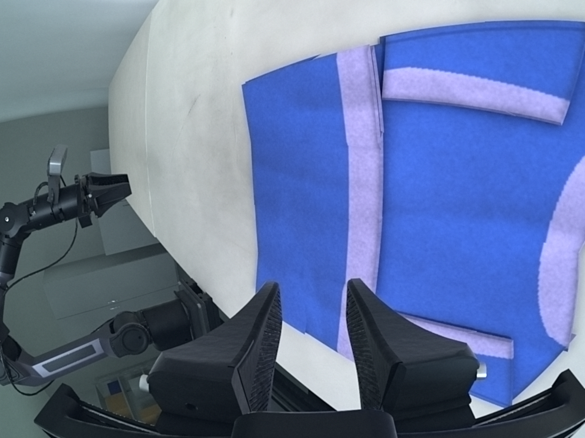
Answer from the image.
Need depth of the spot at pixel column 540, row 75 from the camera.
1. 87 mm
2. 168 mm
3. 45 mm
1
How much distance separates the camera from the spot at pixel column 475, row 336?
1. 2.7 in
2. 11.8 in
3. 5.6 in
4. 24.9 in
3
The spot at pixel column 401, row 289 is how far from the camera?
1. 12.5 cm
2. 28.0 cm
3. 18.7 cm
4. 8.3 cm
3
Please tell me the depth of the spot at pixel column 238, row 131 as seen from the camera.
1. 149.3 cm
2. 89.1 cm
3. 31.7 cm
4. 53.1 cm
3
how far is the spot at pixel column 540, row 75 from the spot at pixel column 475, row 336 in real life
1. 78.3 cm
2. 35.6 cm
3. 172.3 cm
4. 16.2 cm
4
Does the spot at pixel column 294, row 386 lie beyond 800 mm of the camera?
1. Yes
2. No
2
